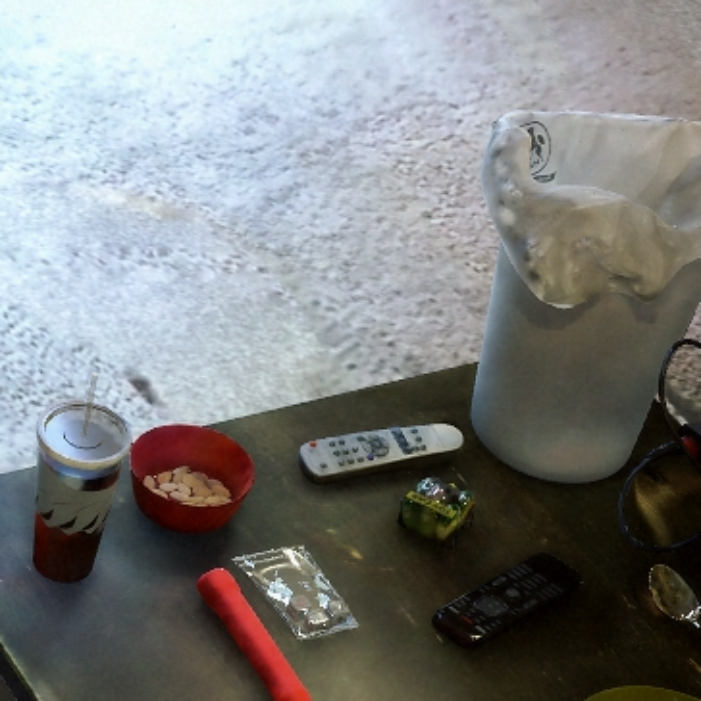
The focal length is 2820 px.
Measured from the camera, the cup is 8 feet away.
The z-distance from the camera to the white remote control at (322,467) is 9 feet.
